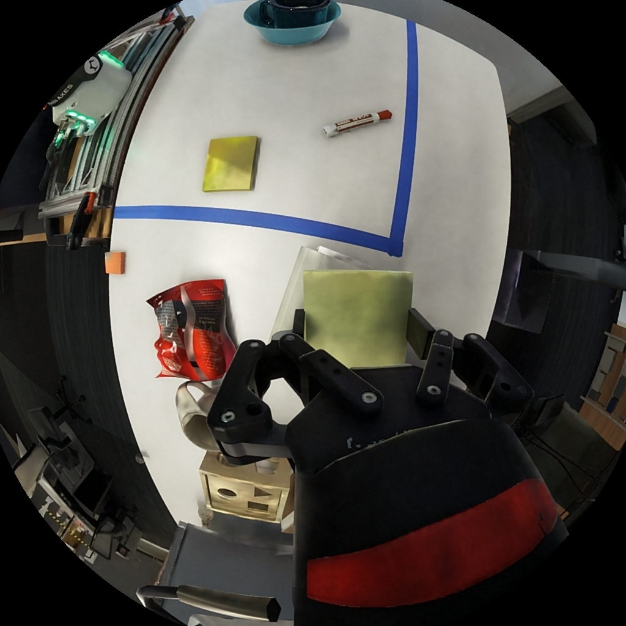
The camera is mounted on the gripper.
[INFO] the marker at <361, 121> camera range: 10.5 in.
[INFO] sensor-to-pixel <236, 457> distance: 3.0 in.
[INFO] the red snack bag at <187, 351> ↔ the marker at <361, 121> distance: 16.8 in.
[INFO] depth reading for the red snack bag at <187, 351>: 11.4 in.
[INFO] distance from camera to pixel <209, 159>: 10.9 in.
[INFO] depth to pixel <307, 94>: 10.4 in.
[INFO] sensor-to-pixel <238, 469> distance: 11.5 in.
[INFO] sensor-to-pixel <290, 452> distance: 2.7 in.
